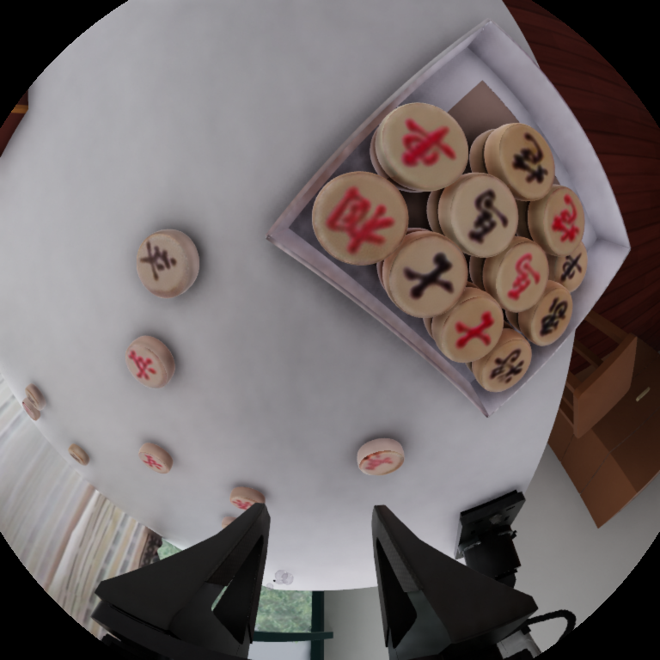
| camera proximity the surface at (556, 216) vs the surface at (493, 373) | surface at (556, 216) |
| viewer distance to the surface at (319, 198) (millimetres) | 63 |
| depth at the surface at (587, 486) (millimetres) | 737 |
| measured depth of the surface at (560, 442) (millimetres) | 1029 |
